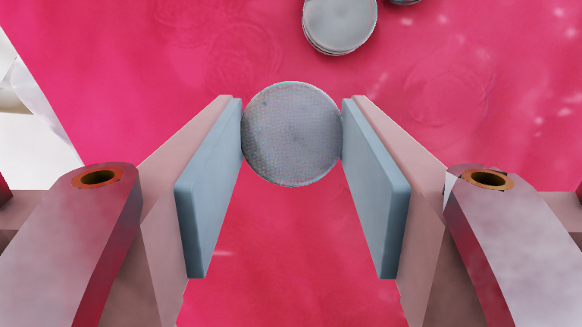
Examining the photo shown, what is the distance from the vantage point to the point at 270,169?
0.107 m

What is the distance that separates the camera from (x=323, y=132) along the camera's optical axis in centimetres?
10.5

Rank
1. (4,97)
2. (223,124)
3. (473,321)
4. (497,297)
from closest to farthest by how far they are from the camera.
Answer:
(497,297) → (473,321) → (223,124) → (4,97)

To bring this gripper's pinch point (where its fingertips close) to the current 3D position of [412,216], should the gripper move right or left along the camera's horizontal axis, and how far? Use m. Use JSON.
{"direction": "right", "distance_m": 0.019}

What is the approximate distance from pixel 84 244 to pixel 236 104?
0.237 ft

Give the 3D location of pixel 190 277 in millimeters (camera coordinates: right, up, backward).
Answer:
(-18, -21, -61)

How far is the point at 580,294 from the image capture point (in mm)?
26

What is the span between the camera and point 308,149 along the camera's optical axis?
0.347 feet

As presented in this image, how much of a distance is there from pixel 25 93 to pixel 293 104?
550 millimetres

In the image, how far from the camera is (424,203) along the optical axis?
48 mm

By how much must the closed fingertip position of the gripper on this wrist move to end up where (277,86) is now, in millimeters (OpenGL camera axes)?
(-4, 12, 8)

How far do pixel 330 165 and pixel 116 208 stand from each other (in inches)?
3.01

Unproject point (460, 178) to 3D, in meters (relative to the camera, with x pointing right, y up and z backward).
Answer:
(0.023, -0.002, -0.045)

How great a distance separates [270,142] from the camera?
10.5 cm

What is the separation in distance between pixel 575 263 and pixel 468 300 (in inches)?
0.76

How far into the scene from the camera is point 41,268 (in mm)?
28

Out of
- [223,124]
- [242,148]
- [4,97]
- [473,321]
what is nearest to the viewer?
[473,321]

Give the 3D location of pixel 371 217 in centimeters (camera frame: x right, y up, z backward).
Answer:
(1.6, -1.1, -6.7)

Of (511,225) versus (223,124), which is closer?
(511,225)

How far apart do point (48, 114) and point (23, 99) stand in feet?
0.122

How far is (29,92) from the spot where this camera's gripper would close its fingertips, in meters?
0.543

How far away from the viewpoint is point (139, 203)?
0.140ft

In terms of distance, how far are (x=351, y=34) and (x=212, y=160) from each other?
11.0 centimetres

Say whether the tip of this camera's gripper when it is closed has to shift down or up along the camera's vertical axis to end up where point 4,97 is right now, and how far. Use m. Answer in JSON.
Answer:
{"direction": "up", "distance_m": 0.128}

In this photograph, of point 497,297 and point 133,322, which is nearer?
point 497,297

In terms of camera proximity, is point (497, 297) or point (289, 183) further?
point (289, 183)

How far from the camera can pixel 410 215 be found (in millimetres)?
54
